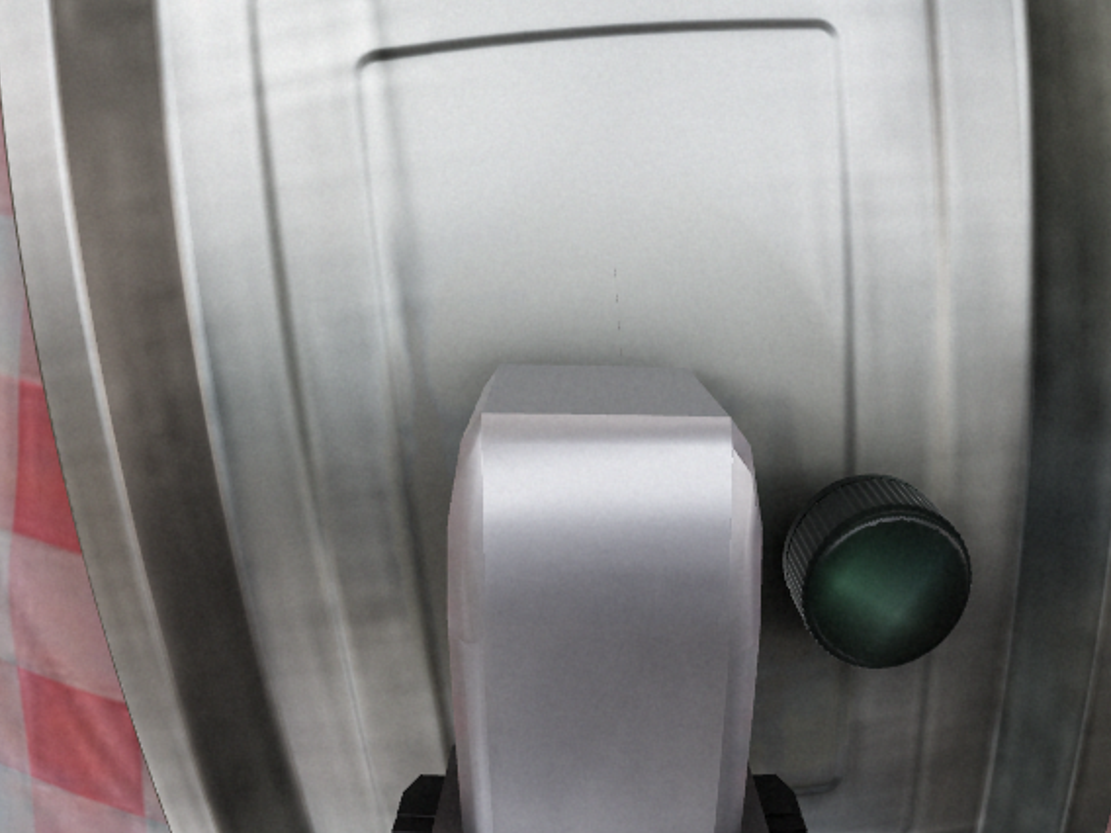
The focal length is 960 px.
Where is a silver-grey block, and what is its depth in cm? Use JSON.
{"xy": [595, 515], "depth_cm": 10.7}
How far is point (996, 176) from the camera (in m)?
0.142
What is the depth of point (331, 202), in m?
0.143
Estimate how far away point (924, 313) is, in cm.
14.9
